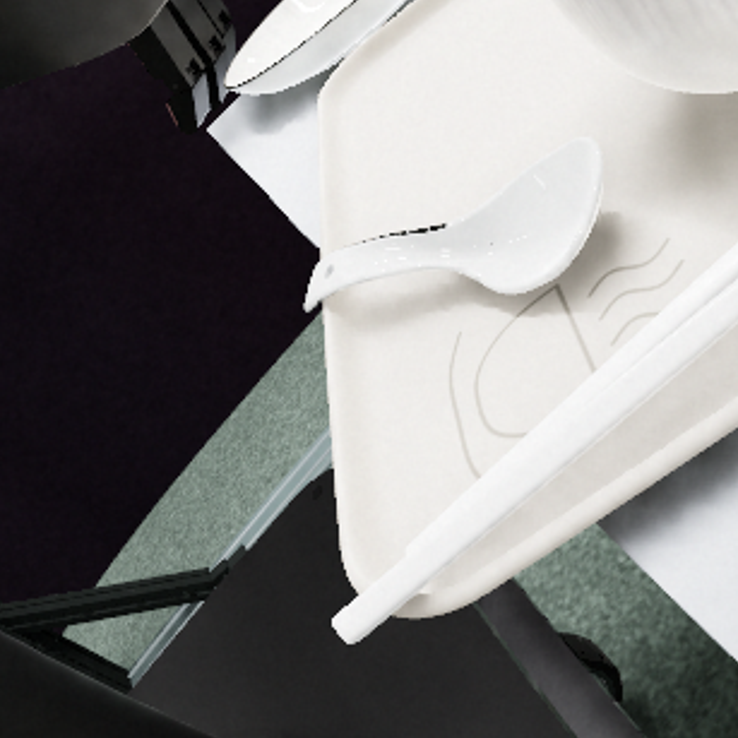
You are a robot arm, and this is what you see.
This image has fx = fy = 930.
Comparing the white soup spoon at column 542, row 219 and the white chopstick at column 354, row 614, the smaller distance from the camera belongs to the white chopstick.
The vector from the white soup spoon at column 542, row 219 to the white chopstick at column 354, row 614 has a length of thirteen centimetres.
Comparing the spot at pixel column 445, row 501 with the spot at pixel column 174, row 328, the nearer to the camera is the spot at pixel column 445, row 501.
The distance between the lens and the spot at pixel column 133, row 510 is one hundred ninety-six centimetres.
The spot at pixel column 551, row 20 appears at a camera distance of thirty-seven centimetres.
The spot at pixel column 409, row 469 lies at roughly twenty-five centimetres from the camera.
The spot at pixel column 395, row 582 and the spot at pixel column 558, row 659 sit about fifty-two centimetres from each other.
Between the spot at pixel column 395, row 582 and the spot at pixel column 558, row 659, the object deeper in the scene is the spot at pixel column 558, row 659.
